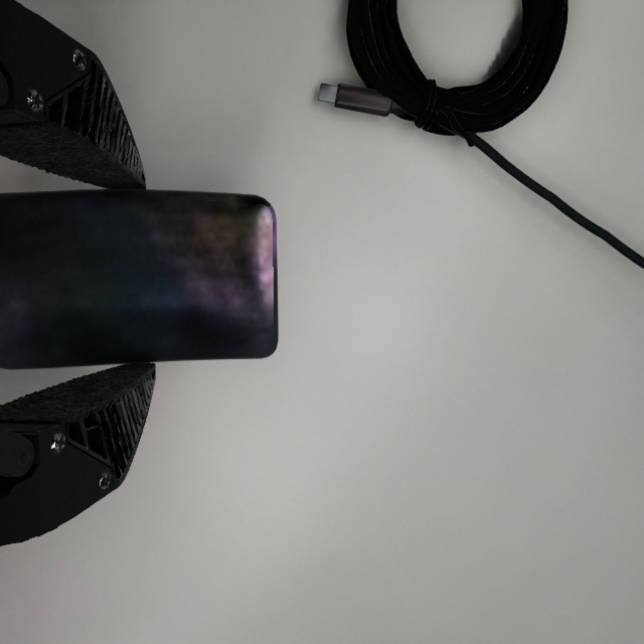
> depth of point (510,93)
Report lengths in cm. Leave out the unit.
24.5
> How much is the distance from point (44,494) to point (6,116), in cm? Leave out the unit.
8.4
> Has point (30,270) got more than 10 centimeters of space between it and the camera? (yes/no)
Yes.
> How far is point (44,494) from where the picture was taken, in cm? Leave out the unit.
12.1
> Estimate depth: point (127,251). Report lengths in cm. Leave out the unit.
18.3
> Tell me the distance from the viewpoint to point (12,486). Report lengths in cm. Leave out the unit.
11.1
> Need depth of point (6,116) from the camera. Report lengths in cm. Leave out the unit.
11.7
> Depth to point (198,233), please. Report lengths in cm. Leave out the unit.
18.4
